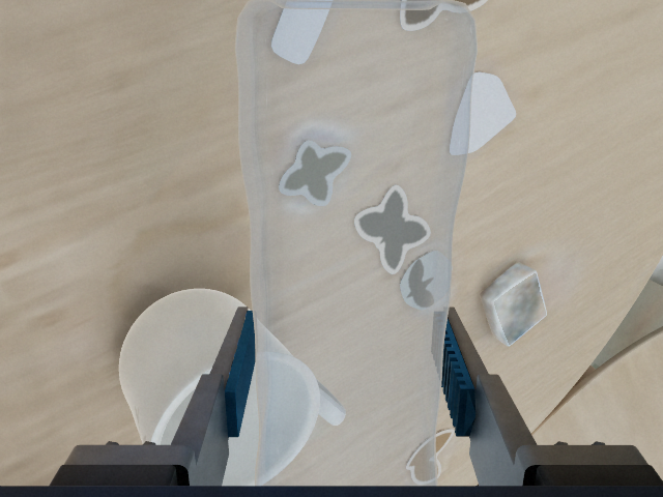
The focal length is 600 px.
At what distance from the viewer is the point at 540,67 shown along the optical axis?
463 mm

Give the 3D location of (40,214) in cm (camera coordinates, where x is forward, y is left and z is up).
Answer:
(31.4, 15.3, 1.8)

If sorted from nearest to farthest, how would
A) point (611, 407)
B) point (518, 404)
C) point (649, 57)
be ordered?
point (649, 57) → point (518, 404) → point (611, 407)

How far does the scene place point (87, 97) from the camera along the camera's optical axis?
0.304m

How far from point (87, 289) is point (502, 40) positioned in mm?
329

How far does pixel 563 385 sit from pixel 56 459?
53.4 centimetres

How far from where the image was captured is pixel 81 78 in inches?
11.76

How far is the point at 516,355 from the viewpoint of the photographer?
60.7 cm

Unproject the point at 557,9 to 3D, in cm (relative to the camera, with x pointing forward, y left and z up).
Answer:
(44.9, -17.0, 17.9)

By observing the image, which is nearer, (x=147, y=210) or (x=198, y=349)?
(x=198, y=349)

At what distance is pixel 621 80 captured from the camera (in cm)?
52.1

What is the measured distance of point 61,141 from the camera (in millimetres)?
305

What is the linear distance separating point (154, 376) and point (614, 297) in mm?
545

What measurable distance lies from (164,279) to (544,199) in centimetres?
34.0

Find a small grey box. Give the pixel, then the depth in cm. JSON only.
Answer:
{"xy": [520, 308], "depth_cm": 54.3}

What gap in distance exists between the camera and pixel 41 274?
327 mm

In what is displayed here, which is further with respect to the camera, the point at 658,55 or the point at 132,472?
the point at 658,55

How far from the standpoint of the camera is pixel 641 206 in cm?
61.9
